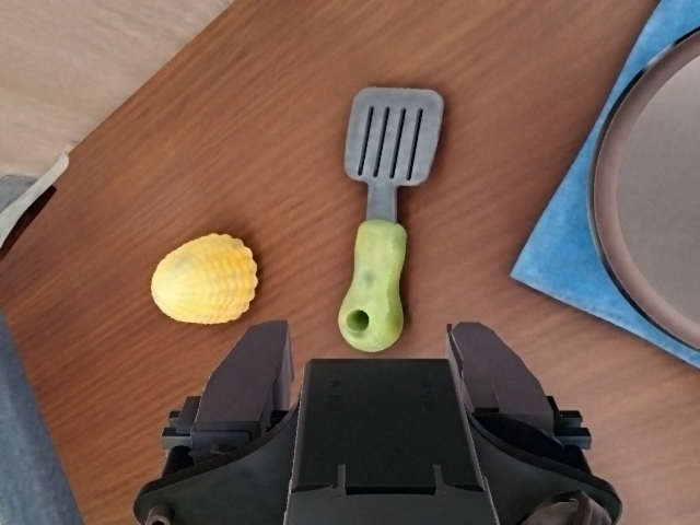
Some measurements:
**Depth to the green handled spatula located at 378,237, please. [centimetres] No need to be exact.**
23 centimeters

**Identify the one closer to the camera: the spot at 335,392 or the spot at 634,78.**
the spot at 335,392

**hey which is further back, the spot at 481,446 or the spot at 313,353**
the spot at 313,353

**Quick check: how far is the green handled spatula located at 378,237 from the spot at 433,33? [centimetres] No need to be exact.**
7 centimeters

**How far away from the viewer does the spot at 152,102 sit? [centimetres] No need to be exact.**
29 centimeters

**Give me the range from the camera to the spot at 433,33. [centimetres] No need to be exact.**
23 centimeters

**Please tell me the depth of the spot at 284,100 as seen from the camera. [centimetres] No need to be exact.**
26 centimeters

